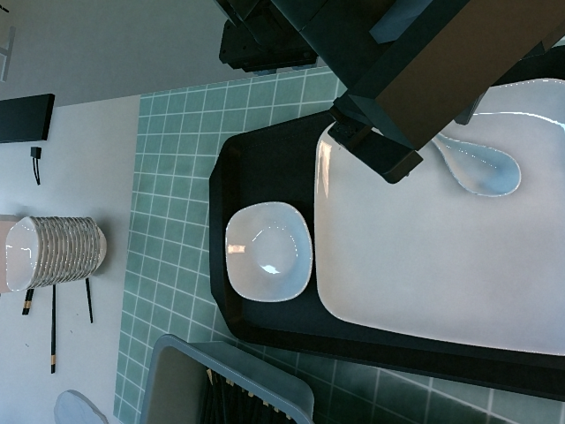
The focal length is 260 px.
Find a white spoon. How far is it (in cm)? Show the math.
Location: (473, 166)
Endpoints: (467, 189), (480, 144)
Size in the image = sqrt((480 - 467)^2 + (189 - 144)^2) = 47 px
Physical size: about 4.4 cm
Distance from the camera = focal length * physical size / size in the image = 260 * 4.4 / 47 = 24.3 cm
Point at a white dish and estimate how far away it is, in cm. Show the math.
Location: (268, 238)
Endpoints: (268, 202), (268, 301)
Size in the image = 301 - 202 = 99 px
Physical size: about 12.7 cm
Distance from the camera = focal length * physical size / size in the image = 260 * 12.7 / 99 = 33.4 cm
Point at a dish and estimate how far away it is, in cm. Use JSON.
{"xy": [68, 251], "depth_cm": 47.6}
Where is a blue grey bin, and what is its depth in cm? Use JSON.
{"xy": [172, 375], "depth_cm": 35.6}
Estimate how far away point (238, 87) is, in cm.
43.0
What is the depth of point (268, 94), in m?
0.400
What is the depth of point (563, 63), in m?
0.232
